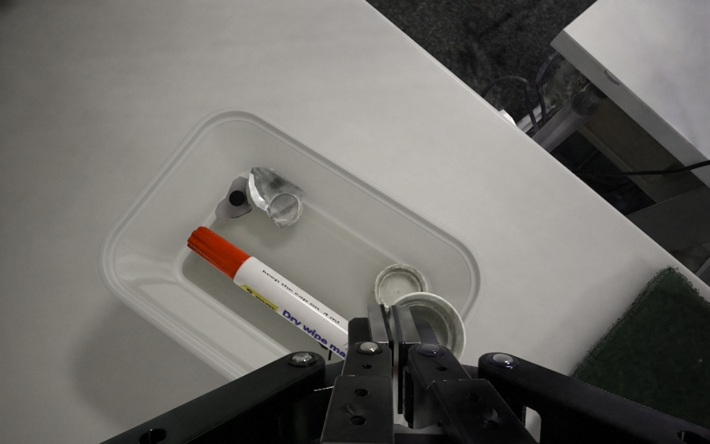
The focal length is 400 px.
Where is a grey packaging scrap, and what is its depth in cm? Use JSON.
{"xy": [270, 193], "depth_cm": 24.8}
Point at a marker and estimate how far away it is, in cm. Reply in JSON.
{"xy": [330, 334], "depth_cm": 22.1}
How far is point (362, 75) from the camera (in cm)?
28.5
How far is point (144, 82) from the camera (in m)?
0.281
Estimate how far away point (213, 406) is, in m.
0.083
